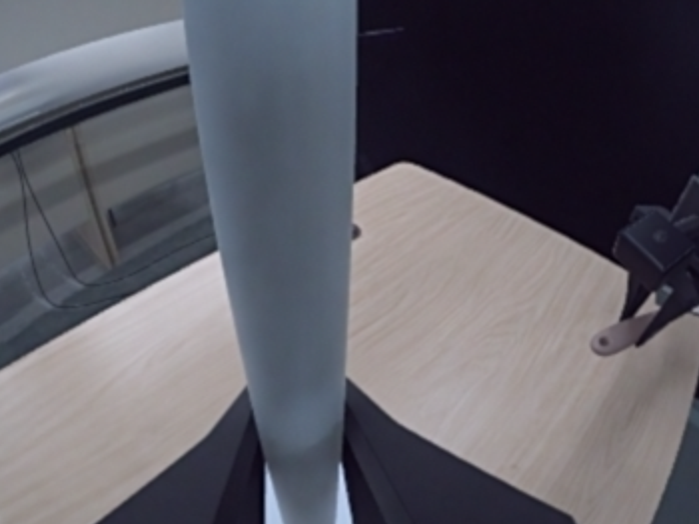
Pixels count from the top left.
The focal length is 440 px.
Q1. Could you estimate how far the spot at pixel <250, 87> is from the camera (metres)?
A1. Estimated at 0.041 metres.

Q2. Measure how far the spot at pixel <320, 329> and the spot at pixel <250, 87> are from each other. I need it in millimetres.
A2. They're about 36 millimetres apart.

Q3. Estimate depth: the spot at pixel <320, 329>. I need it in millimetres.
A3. 64 millimetres or so.

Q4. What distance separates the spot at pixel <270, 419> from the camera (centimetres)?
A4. The camera is 7.9 centimetres from the spot at pixel <270, 419>.

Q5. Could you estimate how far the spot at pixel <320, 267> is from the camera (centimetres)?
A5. Approximately 5.7 centimetres.

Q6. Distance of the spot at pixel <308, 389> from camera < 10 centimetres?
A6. Yep

